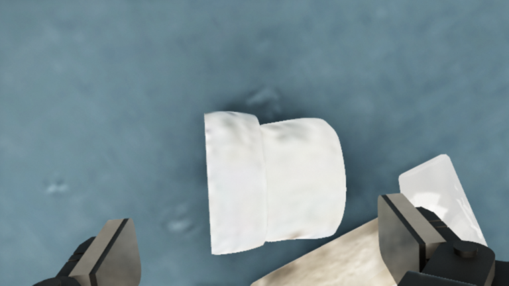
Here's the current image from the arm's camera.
How far must you still advance to be level with the white stepped cylinder located at x=311, y=200?
approximately 1.3cm
Is the spot at x=215, y=65 beyond where the jaws end up after a 10cm advance along their pointing direction?
no
From the gripper's perspective, how far above or below its aim is the white stepped cylinder located at x=311, y=200?
up: 0.5cm
Looking through the gripper camera, what's the vertical distance between the gripper's aim line and the spot at x=139, y=136?
up: 1.6cm
pointing at the spot at x=338, y=249: required horizontal and vertical move
right: 3.7cm and down: 3.3cm
Is the white stepped cylinder located at x=311, y=200 left or right of the gripper, and by how much?
right: 1.9cm
Sideways and up-down adjustment to point the claw at the spot at x=215, y=65?
left: 1.7cm and up: 4.8cm
